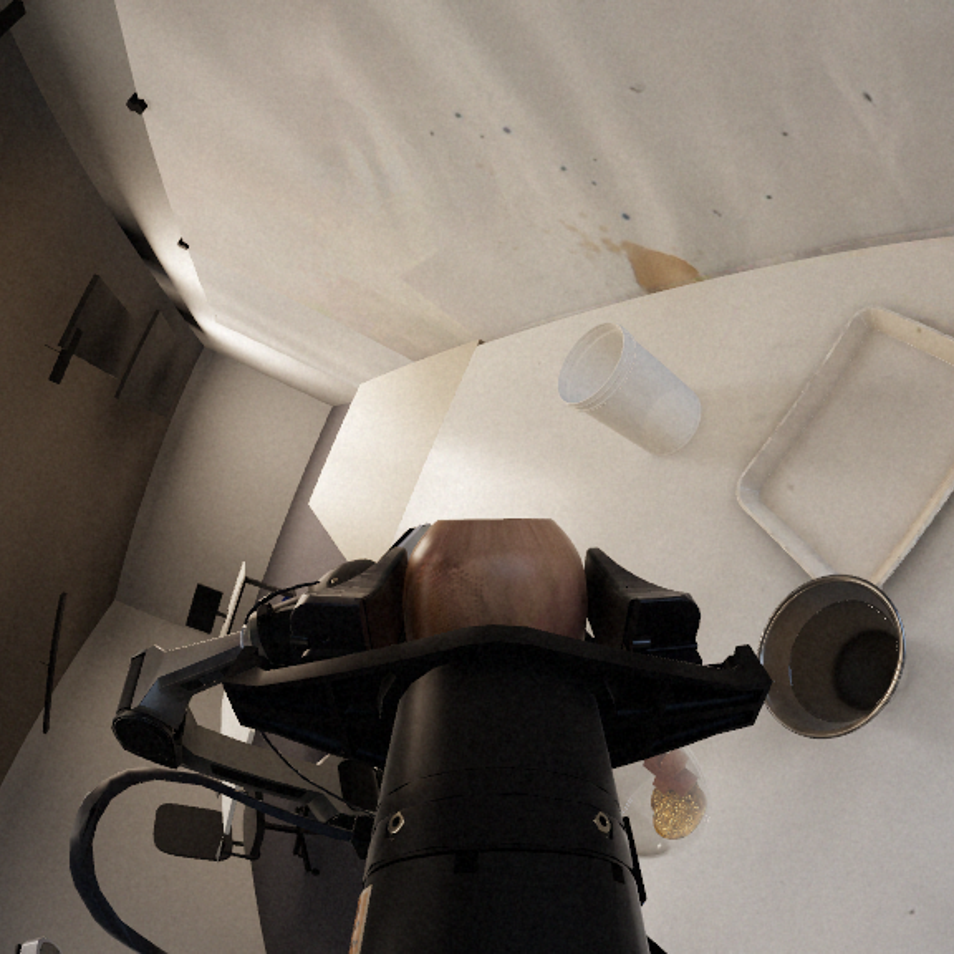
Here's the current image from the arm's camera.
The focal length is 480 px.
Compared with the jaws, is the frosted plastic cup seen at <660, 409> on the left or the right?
Going by the photo, right.
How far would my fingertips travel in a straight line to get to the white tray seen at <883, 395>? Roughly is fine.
Distance is 37 cm.
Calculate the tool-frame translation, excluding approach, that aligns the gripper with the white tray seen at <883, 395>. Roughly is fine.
The gripper should go 34 cm to the right and 7 cm up.
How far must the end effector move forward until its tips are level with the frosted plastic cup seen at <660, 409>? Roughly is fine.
It's 29 cm.
